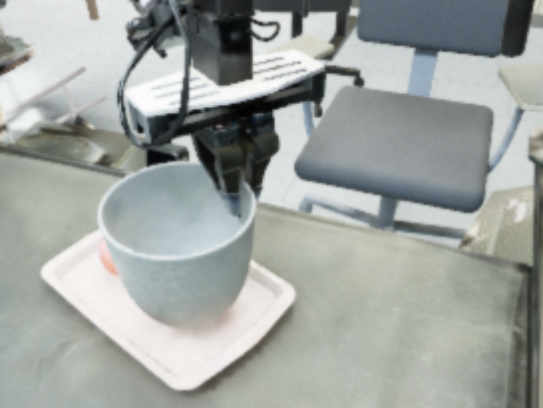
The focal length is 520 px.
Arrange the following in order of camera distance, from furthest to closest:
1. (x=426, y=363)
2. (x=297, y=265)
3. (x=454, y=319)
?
(x=297, y=265)
(x=454, y=319)
(x=426, y=363)

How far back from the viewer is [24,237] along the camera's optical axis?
563 millimetres

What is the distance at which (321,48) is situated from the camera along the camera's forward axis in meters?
1.263

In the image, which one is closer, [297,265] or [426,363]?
[426,363]

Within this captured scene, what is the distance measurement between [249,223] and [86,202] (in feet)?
0.978

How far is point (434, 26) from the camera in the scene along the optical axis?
59.73 inches

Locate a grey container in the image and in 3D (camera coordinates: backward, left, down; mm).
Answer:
(191, 277), at (-381, 60, 57)

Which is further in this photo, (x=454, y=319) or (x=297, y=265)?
(x=297, y=265)

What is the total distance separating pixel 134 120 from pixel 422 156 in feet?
3.406

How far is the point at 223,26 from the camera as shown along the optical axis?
0.359 m

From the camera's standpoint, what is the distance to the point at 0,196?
625 mm

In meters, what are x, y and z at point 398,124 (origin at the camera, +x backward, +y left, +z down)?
(-1.432, -0.340, -0.201)

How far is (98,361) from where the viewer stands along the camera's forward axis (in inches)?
16.98

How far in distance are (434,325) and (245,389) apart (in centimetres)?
18.2

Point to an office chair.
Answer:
(349, 150)

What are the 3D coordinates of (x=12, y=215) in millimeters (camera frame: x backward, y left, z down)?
(-594, 297, 18)

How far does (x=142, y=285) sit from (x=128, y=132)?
114mm

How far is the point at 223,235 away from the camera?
0.488 metres

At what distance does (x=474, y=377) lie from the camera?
1.373ft
